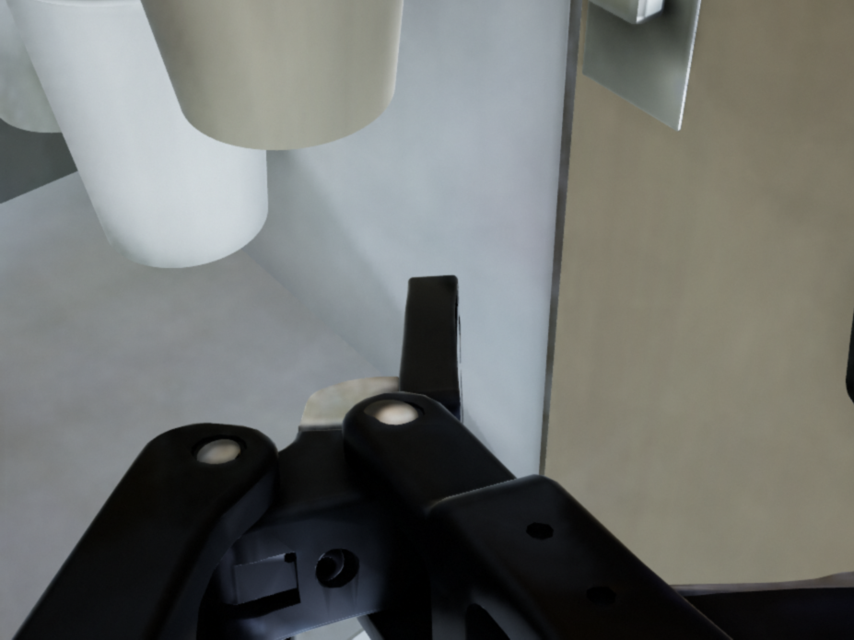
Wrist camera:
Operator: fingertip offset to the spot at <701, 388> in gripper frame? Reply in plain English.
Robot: 31 millimetres right, 58 millimetres down and 80 millimetres forward to reach the spot at <701, 388>.
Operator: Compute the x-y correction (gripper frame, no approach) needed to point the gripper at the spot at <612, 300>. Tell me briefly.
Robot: Shift 13 millimetres right and 44 millimetres down.
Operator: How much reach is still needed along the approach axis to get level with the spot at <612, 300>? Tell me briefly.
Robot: About 102 millimetres, forward only.
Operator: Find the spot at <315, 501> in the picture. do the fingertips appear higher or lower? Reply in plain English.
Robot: In the picture, the fingertips appear higher than the spot at <315, 501>.
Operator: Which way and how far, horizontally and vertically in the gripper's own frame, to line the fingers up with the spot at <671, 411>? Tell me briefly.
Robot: Go 27 millimetres right and 70 millimetres down.
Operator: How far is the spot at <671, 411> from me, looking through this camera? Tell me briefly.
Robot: Looks like 282 millimetres.
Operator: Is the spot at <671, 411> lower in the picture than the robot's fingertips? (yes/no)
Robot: Yes.
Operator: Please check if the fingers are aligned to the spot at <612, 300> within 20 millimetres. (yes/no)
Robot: No
